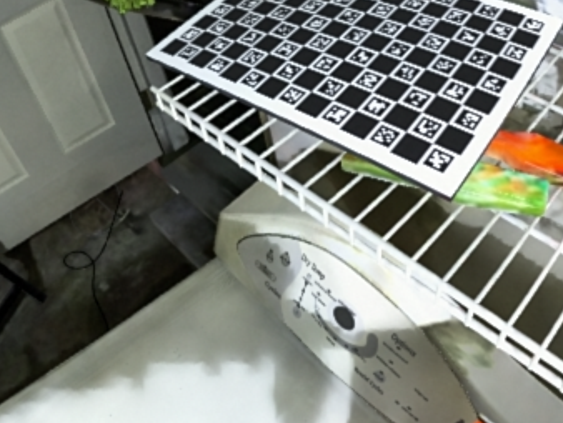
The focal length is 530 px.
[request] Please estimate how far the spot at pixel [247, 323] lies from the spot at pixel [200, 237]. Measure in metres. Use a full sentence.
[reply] Measured in 3D, the distance from the spot at pixel [247, 323] to the spot at pixel [200, 237] is 1.274 m.
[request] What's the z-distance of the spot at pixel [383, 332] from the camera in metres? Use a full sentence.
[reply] The photo places the spot at pixel [383, 332] at a depth of 0.508 m.
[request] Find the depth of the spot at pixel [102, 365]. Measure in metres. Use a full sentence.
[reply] The spot at pixel [102, 365] is at a depth of 0.647 m.
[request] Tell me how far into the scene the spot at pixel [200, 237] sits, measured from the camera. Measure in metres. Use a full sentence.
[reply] From the viewpoint of this photo, the spot at pixel [200, 237] is 1.911 m away.
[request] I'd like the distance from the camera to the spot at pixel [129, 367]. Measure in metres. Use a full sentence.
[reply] In this image, the depth of the spot at pixel [129, 367] is roughly 0.642 m.
